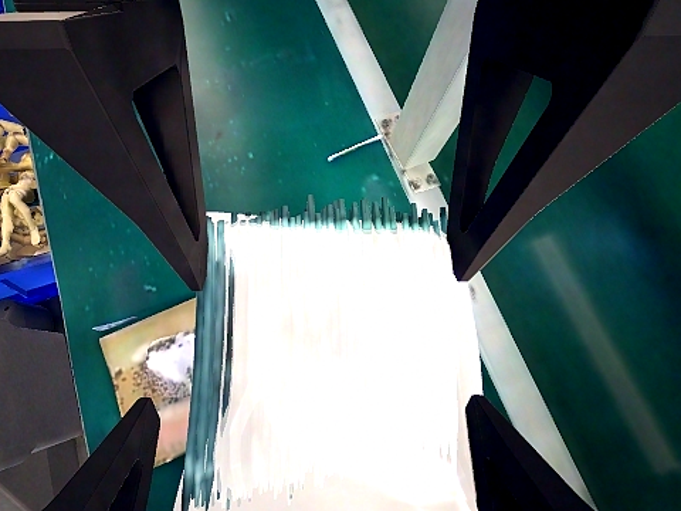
Distance of the point at (620, 97) from the lens?
A) 0.074 meters B) 0.115 meters
Answer: A
Estimate the camera's range to the point at (474, 447).
A) 0.165 meters B) 0.111 meters
Answer: B
How much extra depth does the cream doll legs at (14, 199) have over the point at (82, 480)?
A) 0.400 meters B) 0.265 meters C) 0.175 meters D) 0.605 meters
Answer: D
Distance of the point at (3, 125) from the lens?
A) 8.226 meters B) 1.726 meters C) 0.791 meters D) 3.768 meters
Answer: C
distance the cream doll legs at (14, 199) and the point at (3, 125)
A) 0.066 meters B) 0.126 meters C) 0.466 meters D) 0.243 meters
Answer: D
